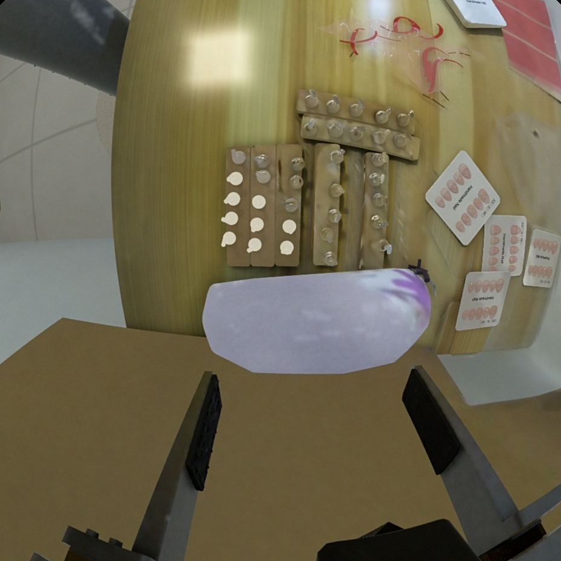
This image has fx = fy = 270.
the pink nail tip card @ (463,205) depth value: 0.232 m
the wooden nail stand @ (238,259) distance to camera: 0.256 m
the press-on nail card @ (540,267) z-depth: 0.242 m
